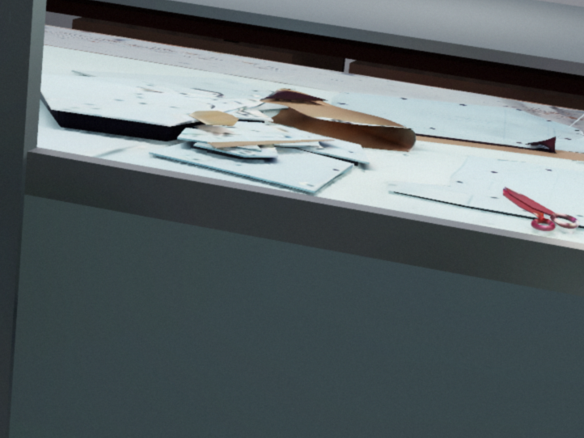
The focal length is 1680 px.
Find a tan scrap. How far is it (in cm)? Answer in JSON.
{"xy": [205, 118], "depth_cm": 365.4}
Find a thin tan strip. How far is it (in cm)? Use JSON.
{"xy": [219, 145], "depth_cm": 349.2}
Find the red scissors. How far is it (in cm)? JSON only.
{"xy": [523, 200], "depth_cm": 342.4}
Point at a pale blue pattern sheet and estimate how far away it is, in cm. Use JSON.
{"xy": [426, 122], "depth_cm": 415.2}
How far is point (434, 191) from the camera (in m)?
3.441
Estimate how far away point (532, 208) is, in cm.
337.7
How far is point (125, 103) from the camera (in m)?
3.742
